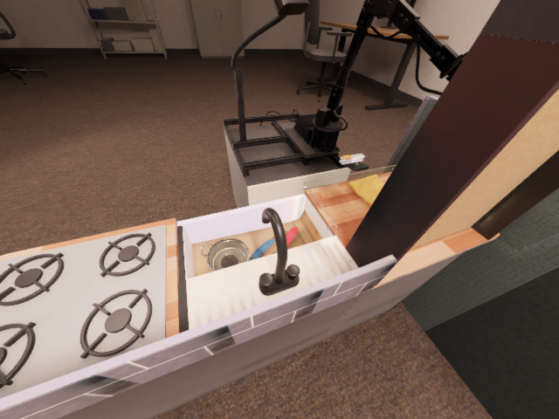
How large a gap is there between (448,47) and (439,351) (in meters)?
0.969

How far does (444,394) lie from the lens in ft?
2.221

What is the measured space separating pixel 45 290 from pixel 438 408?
42.61 inches

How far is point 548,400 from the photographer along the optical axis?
51.8cm

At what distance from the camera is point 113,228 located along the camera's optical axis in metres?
1.080

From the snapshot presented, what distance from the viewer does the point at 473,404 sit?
66.4 cm

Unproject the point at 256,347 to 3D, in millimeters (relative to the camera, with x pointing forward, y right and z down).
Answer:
(425, -49, 291)

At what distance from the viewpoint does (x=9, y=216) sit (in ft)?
3.596

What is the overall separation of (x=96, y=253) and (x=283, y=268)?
36.5 cm

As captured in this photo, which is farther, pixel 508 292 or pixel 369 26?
pixel 508 292

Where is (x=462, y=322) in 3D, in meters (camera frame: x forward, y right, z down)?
(0.671, 0.607, 0.375)

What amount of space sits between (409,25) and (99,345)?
76.9cm

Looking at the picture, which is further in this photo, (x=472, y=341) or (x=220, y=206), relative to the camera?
(x=220, y=206)

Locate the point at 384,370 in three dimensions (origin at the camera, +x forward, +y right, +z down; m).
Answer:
(0.715, 0.372, 0.570)

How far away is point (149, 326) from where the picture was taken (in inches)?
12.16

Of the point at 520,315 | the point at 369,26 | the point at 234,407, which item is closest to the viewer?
the point at 369,26

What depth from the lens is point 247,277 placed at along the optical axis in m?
0.376

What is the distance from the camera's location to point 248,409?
628mm

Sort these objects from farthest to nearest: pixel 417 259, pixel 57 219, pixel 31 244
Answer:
pixel 57 219
pixel 31 244
pixel 417 259

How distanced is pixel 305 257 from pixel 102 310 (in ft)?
1.134

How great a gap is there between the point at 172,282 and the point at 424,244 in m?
0.525

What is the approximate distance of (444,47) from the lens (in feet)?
1.245
